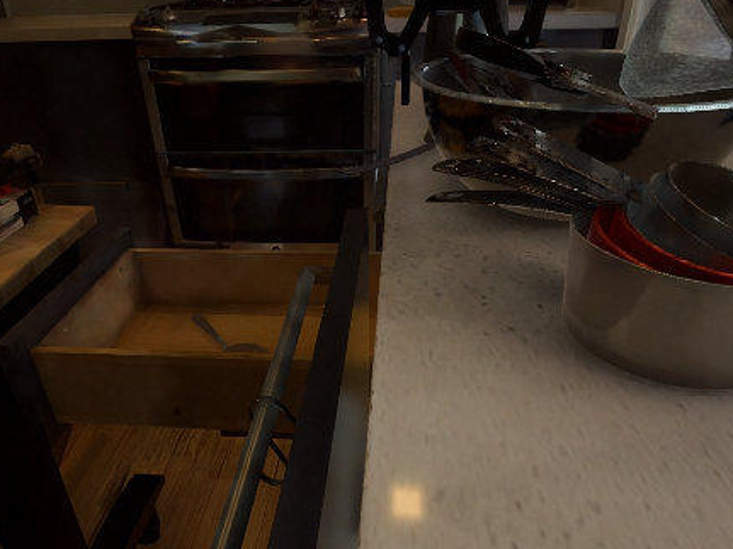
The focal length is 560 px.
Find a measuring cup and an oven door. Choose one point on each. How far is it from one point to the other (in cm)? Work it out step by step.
Measuring cup: at (676, 242), depth ≈ 19.4 cm
Oven door: at (347, 116), depth ≈ 179.1 cm
Offset in the image plane ≈ 58.0 cm
Depth offset = 179.1 − 19.4 = 159.7 cm
Straight-line distance = √(offset in the image plane² + depth offset²) = √(58.0² + 159.7²) = 169.9 cm
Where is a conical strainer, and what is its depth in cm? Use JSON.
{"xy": [672, 46], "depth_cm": 27.7}
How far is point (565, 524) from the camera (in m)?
0.157
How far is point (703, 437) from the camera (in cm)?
18.3
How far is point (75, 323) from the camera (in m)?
0.692
